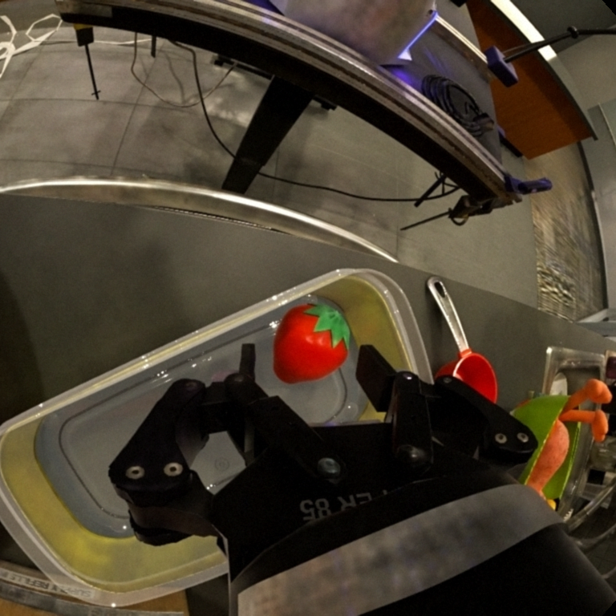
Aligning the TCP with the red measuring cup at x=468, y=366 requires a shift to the right.
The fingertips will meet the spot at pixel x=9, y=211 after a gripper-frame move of 19.1 centimeters to the left, 9.6 centimeters up and 1.0 centimeters forward.
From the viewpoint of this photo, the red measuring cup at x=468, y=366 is 24.5 centimeters away.
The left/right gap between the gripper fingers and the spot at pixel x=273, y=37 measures 1.0 centimeters to the left.
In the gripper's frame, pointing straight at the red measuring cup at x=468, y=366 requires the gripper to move down.
